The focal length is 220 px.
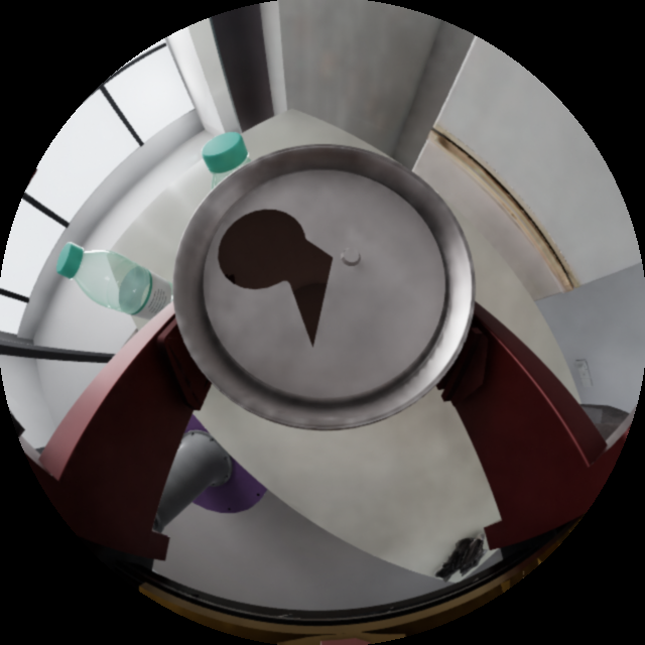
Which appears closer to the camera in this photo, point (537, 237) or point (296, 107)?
point (537, 237)

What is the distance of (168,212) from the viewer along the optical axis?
34.8 cm

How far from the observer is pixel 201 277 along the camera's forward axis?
0.04 meters

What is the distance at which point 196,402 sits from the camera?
0.143ft

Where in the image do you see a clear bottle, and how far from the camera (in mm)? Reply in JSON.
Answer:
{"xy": [118, 287], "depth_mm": 165}

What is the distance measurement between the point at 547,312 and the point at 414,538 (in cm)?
140.9

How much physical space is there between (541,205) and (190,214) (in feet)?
2.33

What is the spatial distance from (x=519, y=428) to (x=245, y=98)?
868 millimetres

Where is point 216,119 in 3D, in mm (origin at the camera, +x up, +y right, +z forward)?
(1545, -809, 1066)

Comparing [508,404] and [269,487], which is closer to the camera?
[508,404]

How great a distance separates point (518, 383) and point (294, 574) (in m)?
1.91

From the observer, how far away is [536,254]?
1.132 ft

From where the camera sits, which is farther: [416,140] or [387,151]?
[387,151]

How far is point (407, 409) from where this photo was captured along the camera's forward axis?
0.969ft

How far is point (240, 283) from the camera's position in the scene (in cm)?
7.6

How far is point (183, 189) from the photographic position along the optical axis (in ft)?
1.17

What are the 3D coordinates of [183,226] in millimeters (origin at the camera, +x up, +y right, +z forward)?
(182, -262, 341)

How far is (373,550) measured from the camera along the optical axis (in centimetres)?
24.8
